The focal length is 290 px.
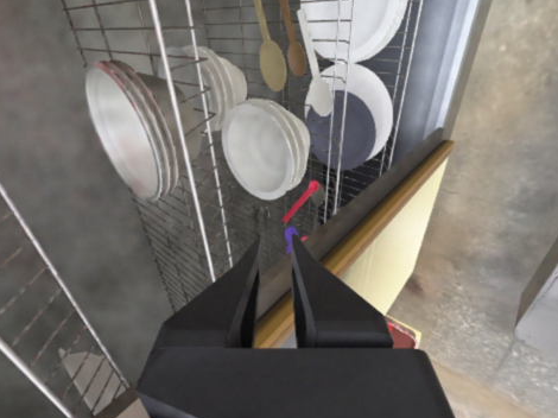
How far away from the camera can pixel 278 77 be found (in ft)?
1.757

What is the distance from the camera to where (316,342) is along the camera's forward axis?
0.074 m

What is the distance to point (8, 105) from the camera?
43.2 cm

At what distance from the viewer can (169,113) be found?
27.9 centimetres

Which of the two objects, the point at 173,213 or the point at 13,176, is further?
the point at 173,213

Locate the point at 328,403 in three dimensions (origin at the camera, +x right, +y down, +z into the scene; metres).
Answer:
(0.011, 0.042, 0.063)

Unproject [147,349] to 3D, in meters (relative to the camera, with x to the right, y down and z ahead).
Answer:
(-0.373, 0.399, 0.819)

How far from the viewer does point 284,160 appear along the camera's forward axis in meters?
0.549

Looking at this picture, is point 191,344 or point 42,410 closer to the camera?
point 191,344

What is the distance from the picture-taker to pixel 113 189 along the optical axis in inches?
23.29

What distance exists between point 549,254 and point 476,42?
729 millimetres

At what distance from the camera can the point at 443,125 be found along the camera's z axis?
85.4cm

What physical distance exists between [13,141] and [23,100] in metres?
0.067

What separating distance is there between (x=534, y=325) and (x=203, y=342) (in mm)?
1267

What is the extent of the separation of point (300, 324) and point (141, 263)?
0.680m

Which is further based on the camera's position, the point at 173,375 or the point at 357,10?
the point at 357,10

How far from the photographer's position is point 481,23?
759mm
